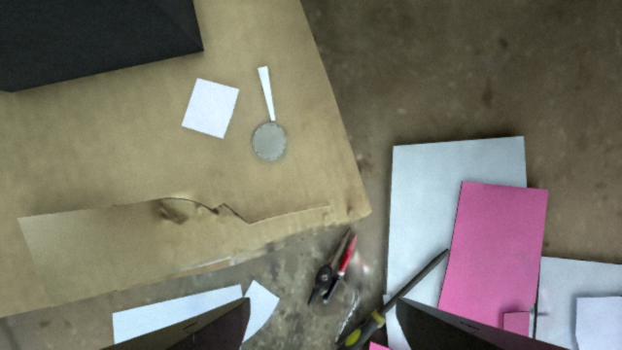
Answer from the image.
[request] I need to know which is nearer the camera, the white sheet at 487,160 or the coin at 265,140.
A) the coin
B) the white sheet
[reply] A
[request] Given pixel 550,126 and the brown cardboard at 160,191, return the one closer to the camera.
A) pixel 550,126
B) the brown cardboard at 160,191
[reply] B
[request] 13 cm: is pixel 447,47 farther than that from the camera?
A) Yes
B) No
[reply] A
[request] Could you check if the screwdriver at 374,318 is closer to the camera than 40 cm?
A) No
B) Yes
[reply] B
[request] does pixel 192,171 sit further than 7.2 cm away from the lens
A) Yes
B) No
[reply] A
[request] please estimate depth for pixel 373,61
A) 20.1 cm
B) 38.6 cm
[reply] A
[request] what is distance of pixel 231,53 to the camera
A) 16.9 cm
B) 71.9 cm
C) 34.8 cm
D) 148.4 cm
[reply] A
